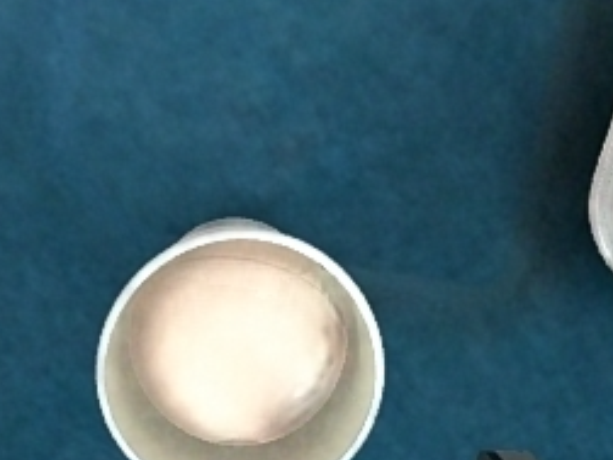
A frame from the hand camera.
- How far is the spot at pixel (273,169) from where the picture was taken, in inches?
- 12.2 inches.
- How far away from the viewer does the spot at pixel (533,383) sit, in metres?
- 0.330 metres.
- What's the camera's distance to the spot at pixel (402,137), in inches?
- 12.3 inches.
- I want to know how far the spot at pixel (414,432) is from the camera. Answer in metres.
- 0.330 metres.
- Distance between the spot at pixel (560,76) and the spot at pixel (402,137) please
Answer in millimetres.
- 53 millimetres.
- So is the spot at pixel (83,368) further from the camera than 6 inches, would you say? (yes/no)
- Yes.
